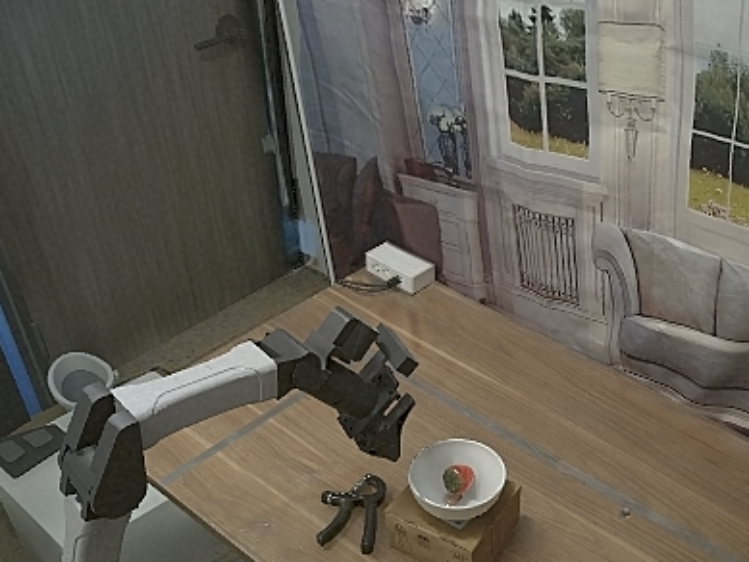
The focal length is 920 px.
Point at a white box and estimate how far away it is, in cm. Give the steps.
Position in the image: (387, 256)
Edge pixels: (366, 252), (431, 284)
Span in pixels = sqrt((431 - 366)^2 + (284 - 252)^2) = 72 px
Real span ≈ 15.9 cm
Distance from the camera = focal length * real span / span in pixels = 920 * 15.9 / 72 = 203.2 cm
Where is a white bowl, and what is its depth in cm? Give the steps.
Position in the image: (484, 491)
Edge pixels: (408, 479), (506, 479)
Span in pixels = 506 - 408 = 98 px
Real span ≈ 14.5 cm
Distance from the camera = focal length * real span / span in pixels = 920 * 14.5 / 98 = 136.1 cm
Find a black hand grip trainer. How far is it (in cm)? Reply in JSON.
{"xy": [372, 501], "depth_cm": 148.0}
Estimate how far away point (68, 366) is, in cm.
269.9
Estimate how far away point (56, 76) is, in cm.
250.3
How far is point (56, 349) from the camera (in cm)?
284.5
